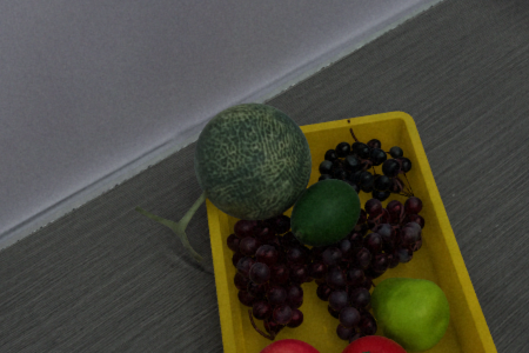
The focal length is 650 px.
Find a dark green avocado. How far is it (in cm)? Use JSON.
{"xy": [335, 217], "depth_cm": 65.1}
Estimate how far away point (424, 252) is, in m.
0.73
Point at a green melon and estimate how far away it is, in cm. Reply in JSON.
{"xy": [267, 147], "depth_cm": 63.4}
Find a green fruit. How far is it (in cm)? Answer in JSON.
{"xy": [403, 307], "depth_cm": 61.8}
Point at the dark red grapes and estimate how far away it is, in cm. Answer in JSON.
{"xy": [248, 277], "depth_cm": 66.7}
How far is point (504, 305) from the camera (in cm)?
70.0
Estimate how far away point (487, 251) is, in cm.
73.7
